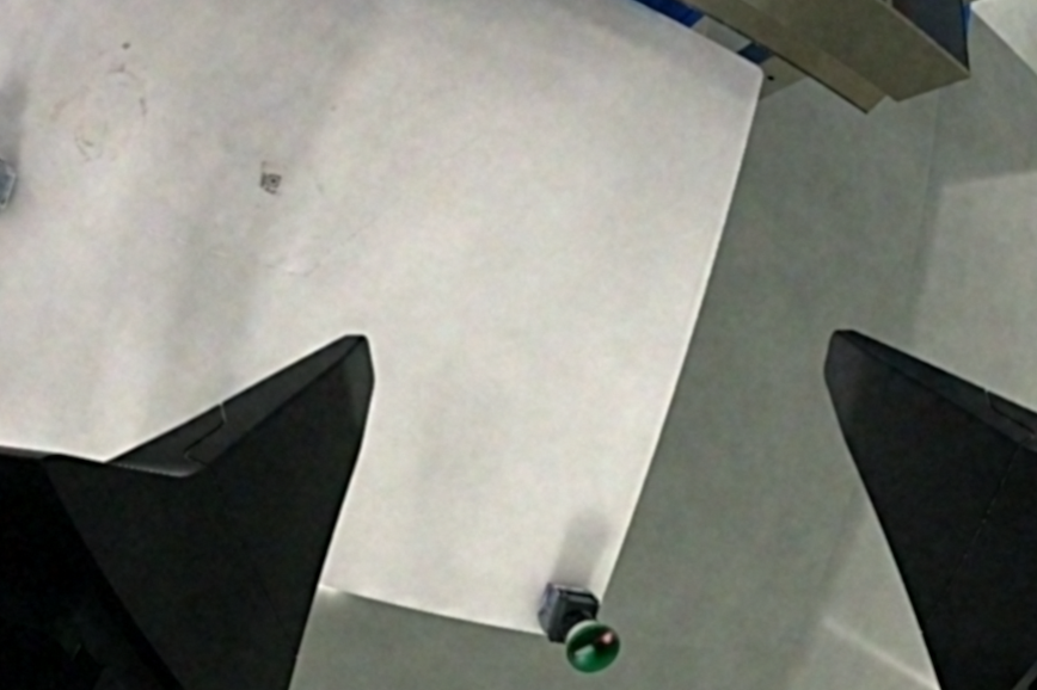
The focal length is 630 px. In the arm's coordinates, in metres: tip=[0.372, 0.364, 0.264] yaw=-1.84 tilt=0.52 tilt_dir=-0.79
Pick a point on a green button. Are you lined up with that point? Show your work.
Green button: at (556, 614)
Spot straight below the gripper: (436, 323)
Error right in the image ≈ 0.075 m
Error up in the image ≈ -0.214 m
Image right, in the arm's axes = (cos(yaw), sin(yaw)) = (cos(-1.84), sin(-1.84)) = (-0.266, -0.964)
Image up, in the arm's axes = (-sin(yaw), cos(yaw)) = (0.964, -0.266)
Move = error right × image right + error up × image up = 0.075 × (-0.266, -0.964) + (-0.214) × (0.964, -0.266) = (-0.226, -0.015) m
Goal = tip + move = (0.372, 0.364) + (-0.226, -0.015) = (0.146, 0.349) m
Distance to move = √((-0.226)² + (-0.015)²) = 0.226 m
Lined up (within 0.02 m)? 0.226 ≥ 0.02, so no
